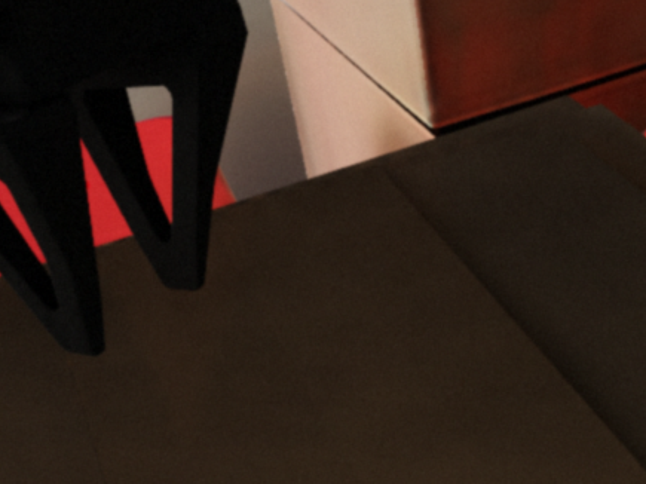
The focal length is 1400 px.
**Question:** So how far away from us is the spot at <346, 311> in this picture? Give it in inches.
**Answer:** 19.2 inches

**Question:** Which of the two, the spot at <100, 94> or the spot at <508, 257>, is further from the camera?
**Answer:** the spot at <508, 257>

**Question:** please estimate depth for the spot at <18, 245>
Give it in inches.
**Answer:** 14.1 inches

